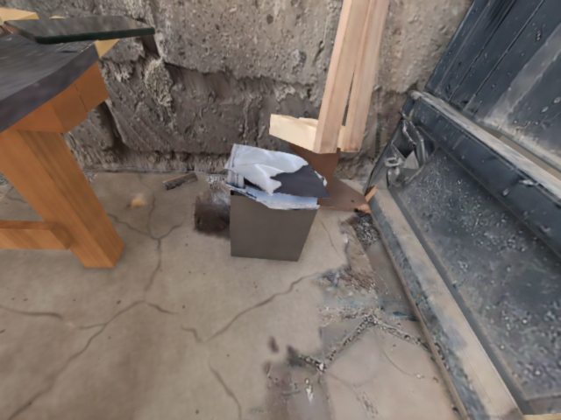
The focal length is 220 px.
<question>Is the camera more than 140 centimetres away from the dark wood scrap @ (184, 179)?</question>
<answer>Nope.</answer>
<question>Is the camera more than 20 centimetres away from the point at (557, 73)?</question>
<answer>Yep.</answer>
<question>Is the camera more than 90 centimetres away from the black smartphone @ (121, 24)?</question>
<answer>Nope.</answer>
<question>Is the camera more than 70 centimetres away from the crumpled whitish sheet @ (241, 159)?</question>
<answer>Nope.</answer>
